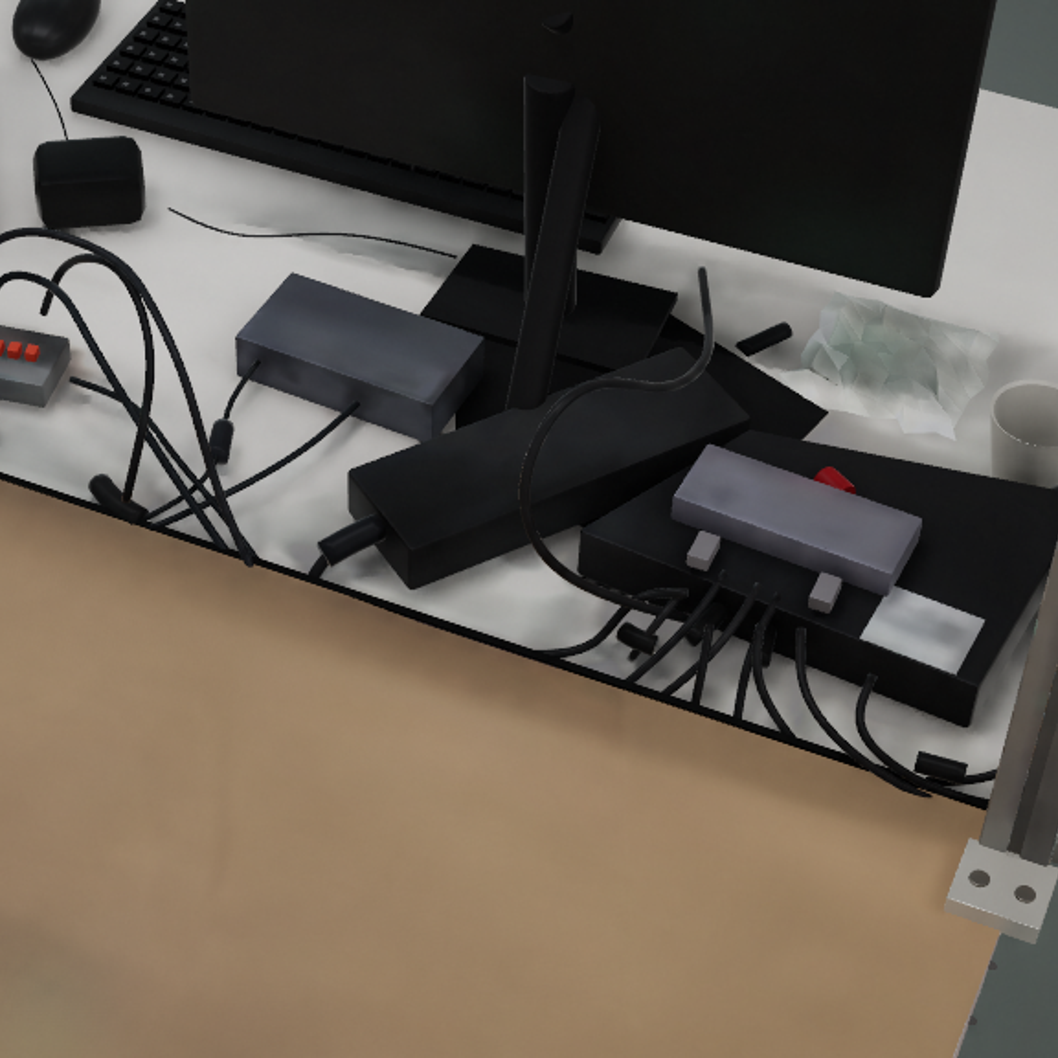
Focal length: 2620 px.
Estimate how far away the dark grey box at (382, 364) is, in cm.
176.9
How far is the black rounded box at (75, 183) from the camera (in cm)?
185.1
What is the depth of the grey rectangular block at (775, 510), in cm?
160.7
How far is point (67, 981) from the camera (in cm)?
140.7
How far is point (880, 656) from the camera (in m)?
1.557
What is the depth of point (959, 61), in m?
1.560
